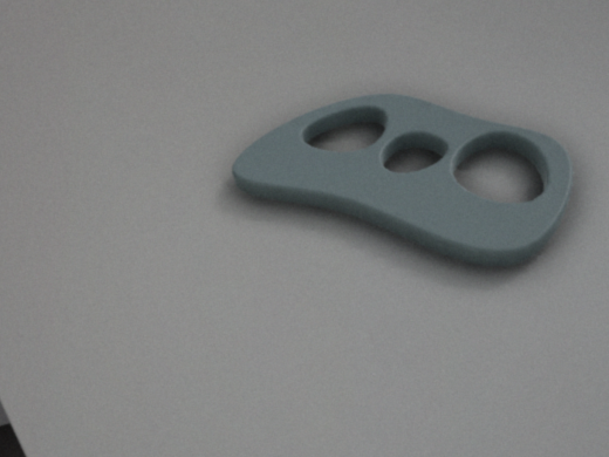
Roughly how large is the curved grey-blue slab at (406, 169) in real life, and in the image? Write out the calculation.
True size ≈ 10.3 cm
Opposite edges: (269, 131), (564, 214)
Apparent size = √((564 - 269)² + (214 - 131)²) = 306 px
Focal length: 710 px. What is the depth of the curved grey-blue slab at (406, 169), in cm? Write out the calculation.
Distance = focal length · true size / apparent size = 710 · 10.3 / 306 = 23.9 cm
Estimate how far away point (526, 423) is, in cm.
18.0
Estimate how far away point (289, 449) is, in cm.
18.7
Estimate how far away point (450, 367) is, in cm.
19.3
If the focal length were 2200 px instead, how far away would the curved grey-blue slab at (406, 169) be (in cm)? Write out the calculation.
Distance = focal length · true size / apparent size = 2200 · 10.3 / 306 = 74.1 cm
